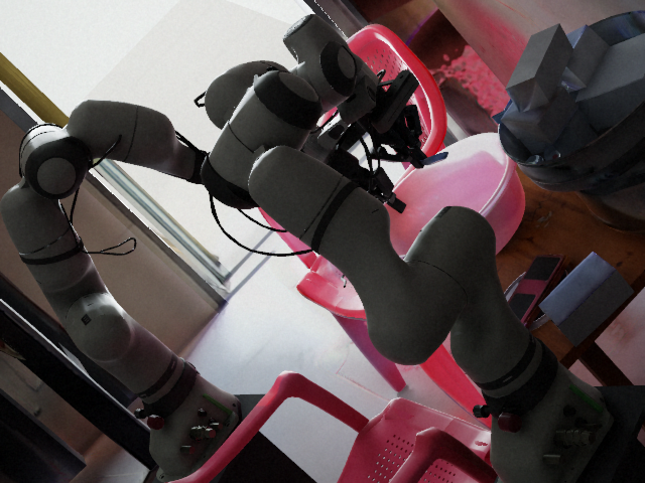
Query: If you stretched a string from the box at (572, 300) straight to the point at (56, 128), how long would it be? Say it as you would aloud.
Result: Three feet
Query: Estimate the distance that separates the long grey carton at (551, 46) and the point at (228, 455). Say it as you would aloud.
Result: Three feet
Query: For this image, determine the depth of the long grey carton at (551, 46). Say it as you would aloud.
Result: Eight feet
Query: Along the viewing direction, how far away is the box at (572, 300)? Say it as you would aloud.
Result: Eight feet
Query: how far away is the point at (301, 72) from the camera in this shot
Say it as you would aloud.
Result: Eight feet
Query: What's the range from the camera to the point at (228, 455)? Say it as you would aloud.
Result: Nine feet
